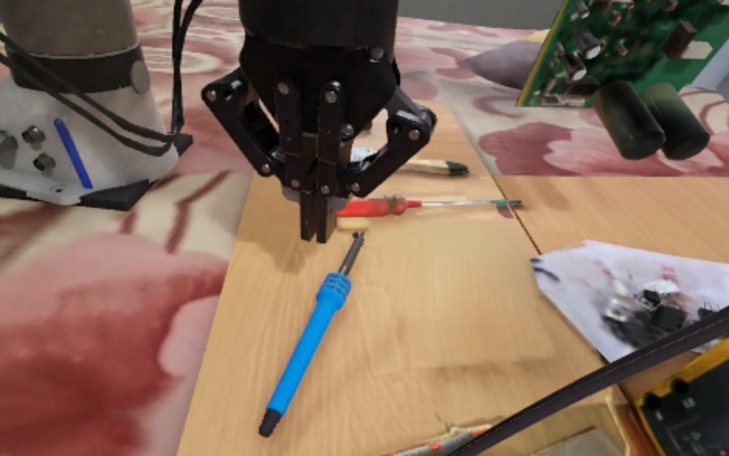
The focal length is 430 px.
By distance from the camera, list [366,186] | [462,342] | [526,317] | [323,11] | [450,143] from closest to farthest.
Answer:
1. [323,11]
2. [366,186]
3. [462,342]
4. [526,317]
5. [450,143]

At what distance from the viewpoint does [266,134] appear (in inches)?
10.58

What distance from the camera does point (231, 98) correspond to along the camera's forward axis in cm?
23.8

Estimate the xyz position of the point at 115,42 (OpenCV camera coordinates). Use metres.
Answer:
(-0.241, -0.180, 0.432)

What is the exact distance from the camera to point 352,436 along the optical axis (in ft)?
0.921

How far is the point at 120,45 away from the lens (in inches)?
17.23

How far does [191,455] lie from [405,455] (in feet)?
0.421

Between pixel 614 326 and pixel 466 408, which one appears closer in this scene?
pixel 466 408

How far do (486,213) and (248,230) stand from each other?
26.8cm

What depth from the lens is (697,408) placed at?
0.872ft

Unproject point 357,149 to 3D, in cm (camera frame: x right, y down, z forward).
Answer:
(-0.8, -10.6, 58.2)

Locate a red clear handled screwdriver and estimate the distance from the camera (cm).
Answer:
[380,202], 47.2 cm

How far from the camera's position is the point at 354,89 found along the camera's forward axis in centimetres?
21.5

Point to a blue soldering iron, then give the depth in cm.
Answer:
(317, 328), 32.9 cm

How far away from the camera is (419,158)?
1.980 ft

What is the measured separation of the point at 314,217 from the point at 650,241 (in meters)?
0.414

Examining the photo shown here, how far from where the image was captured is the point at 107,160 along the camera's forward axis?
0.470 m

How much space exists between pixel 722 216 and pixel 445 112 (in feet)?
1.411

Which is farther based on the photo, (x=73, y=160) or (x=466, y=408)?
(x=73, y=160)
